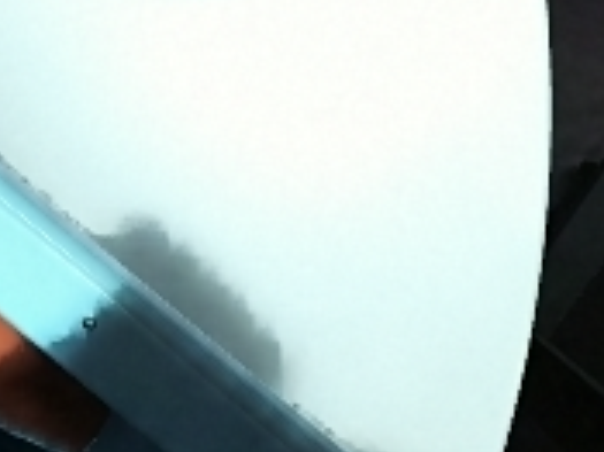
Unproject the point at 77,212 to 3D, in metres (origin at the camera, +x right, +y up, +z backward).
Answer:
(-0.078, 0.005, -0.310)

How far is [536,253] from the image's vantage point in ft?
1.085

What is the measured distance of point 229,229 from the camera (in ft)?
1.041

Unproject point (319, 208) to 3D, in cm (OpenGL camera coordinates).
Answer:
(0.4, 0.6, -31.9)

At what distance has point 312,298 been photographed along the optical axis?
0.325m

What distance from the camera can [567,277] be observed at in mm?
1341

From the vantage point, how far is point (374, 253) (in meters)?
0.325

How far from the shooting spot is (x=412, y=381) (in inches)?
13.18

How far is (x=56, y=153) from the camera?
0.305 m

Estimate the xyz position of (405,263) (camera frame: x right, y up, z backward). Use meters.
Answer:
(0.033, -0.013, -0.326)

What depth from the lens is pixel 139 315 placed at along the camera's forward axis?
218mm

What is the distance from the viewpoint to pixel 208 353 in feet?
0.736
